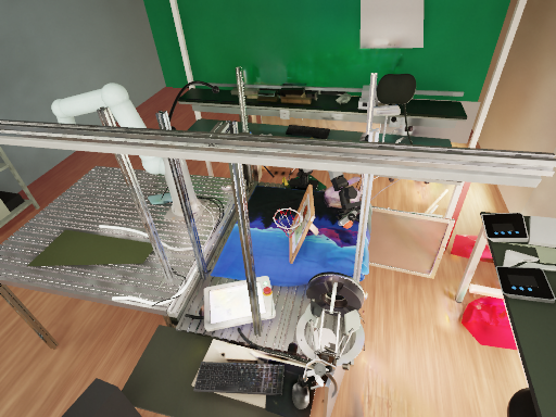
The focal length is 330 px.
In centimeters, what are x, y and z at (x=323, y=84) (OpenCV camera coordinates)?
(37.9, -104.7, 281.7)

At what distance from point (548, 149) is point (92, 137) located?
3.09 meters

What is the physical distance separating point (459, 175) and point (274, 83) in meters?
2.50

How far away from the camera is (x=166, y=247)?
1.82 m

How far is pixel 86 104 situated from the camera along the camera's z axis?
1.67 meters

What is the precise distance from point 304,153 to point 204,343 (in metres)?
1.14

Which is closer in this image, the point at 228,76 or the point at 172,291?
the point at 172,291

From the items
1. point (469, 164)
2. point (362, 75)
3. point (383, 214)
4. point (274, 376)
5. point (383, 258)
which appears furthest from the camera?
point (362, 75)

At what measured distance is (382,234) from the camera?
92.29 inches

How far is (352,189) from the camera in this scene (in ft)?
5.97

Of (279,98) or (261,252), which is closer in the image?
(261,252)

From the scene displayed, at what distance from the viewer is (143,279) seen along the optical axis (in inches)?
65.40

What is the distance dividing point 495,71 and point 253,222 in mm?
2031

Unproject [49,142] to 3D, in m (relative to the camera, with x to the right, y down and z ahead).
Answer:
(-0.633, -0.182, 0.927)

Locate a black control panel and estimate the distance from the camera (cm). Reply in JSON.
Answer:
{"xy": [530, 287], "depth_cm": 153.5}

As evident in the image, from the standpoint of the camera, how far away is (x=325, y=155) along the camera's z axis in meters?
0.74

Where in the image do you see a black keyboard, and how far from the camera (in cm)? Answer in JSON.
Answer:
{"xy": [229, 380], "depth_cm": 131.8}

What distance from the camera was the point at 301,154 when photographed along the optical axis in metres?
0.76

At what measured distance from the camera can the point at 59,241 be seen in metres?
1.91
